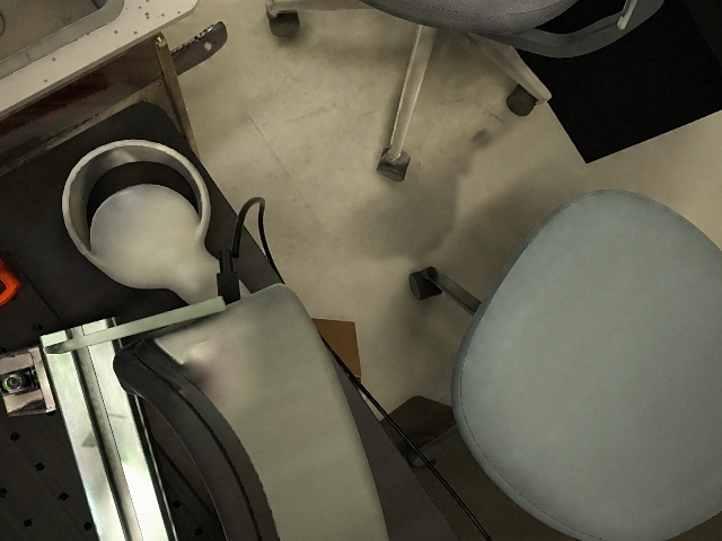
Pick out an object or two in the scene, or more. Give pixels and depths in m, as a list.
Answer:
- white hand controller (139, 241): 0.354 m
- headset (248, 436): 0.249 m
- chair (502, 27): 0.730 m

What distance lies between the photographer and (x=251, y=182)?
3.613 feet

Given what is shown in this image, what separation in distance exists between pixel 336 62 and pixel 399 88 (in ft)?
0.475

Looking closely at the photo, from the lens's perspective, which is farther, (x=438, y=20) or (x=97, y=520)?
(x=438, y=20)

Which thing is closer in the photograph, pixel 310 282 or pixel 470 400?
pixel 470 400

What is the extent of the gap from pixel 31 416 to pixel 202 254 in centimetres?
15.2

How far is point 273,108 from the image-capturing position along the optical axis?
3.675 ft

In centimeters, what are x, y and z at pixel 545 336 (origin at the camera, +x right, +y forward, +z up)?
(24.8, 72.9, -8.9)

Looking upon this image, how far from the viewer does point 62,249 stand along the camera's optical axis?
0.381m

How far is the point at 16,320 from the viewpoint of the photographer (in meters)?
0.362

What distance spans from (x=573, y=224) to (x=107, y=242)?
0.618 meters

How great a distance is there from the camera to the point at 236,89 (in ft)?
3.631

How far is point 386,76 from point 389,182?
0.231 metres

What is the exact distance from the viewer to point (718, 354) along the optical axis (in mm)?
774

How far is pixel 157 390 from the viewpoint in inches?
9.79

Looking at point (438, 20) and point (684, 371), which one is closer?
point (438, 20)

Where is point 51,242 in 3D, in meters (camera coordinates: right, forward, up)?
(-0.212, 0.380, 0.019)

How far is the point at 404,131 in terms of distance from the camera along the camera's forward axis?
106.2 cm
